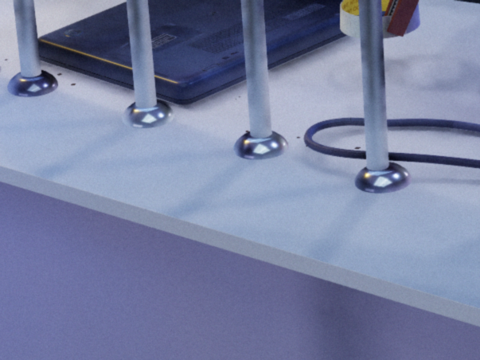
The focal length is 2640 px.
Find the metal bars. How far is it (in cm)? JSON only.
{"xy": [390, 172], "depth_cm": 246.7}
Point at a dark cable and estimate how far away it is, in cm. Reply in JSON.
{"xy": [407, 121], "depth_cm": 259.1}
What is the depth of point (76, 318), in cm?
265.0
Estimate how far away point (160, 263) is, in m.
2.54
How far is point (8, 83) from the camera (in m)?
2.74
